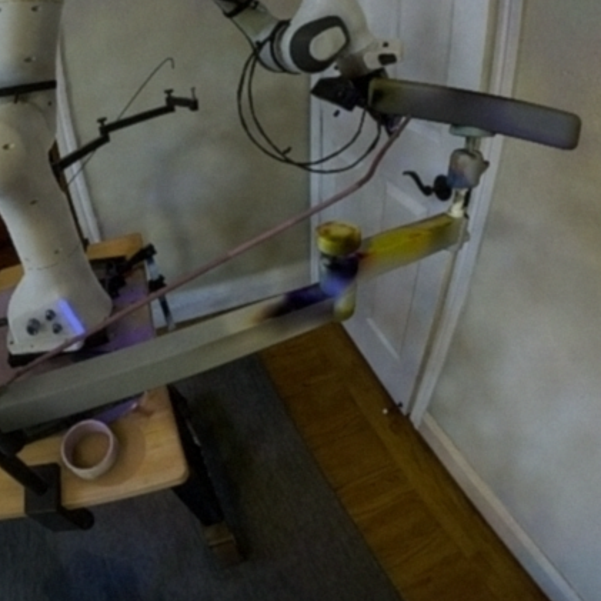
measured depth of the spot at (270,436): 1.349 m
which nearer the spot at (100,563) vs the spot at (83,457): the spot at (83,457)
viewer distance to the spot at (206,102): 1.235 m
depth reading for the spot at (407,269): 1.095 m
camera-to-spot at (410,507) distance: 1.113 m
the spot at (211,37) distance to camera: 1.087 m
